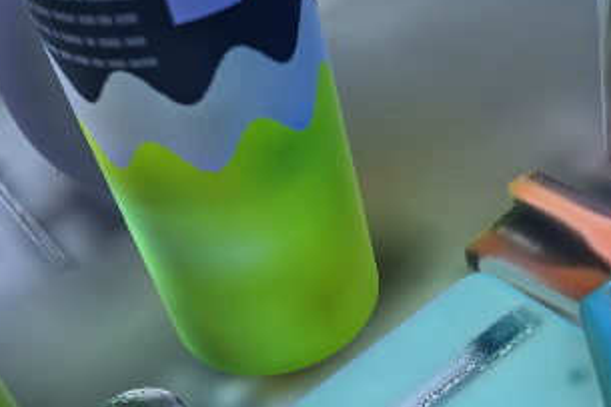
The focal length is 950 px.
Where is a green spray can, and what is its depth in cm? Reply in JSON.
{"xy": [237, 73], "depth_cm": 19.7}
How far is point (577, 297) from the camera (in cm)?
25.9
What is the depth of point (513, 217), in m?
0.28
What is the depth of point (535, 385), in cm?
24.2
